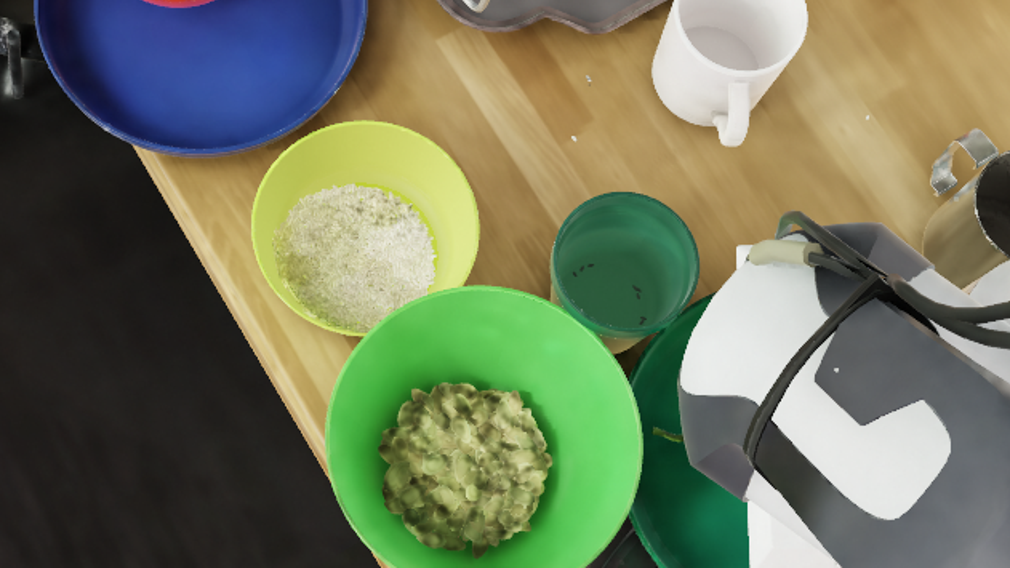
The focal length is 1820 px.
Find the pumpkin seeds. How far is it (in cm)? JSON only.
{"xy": [503, 520], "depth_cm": 93.8}
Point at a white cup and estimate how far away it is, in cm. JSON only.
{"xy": [727, 50], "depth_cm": 105.0}
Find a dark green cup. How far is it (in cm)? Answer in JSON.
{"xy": [621, 247], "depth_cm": 98.3}
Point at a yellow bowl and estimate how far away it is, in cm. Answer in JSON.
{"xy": [404, 149], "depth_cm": 98.9}
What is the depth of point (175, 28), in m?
1.034
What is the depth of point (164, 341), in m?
1.756
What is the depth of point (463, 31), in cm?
104.8
